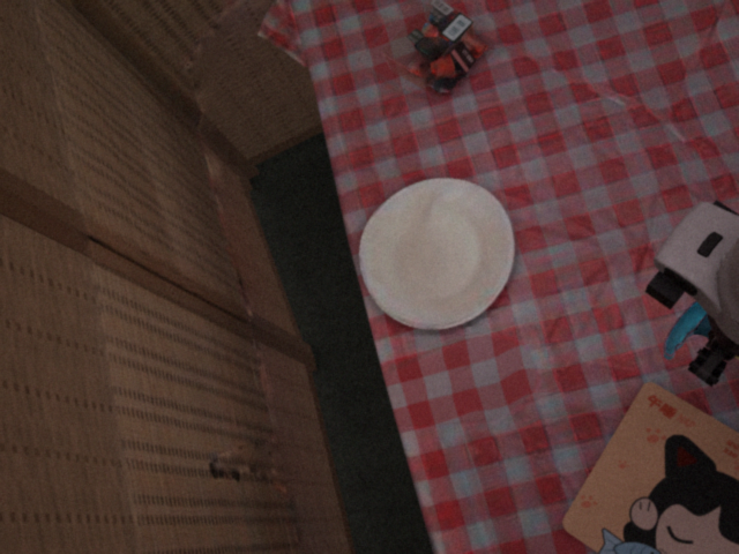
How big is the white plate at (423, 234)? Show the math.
True size ≈ 20.5 cm
Edge pixels: (367, 289), (509, 218)
Size in pixels = √((509 − 367)² + (289 − 218)²) = 159 px
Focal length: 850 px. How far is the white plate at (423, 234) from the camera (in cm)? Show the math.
Distance from the camera = focal length × true size / size in pixels = 850 × 20.5 / 159 = 109.6 cm
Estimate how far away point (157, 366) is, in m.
1.121
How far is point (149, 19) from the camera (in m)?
1.483
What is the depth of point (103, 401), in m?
0.957
